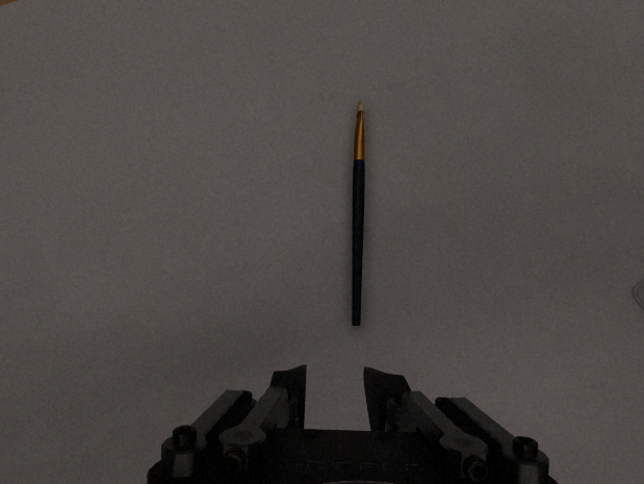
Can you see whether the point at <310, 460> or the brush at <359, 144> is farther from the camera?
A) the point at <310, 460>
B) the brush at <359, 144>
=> B
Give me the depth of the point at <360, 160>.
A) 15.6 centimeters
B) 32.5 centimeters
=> B
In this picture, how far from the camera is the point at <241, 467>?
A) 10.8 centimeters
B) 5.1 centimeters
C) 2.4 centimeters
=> A
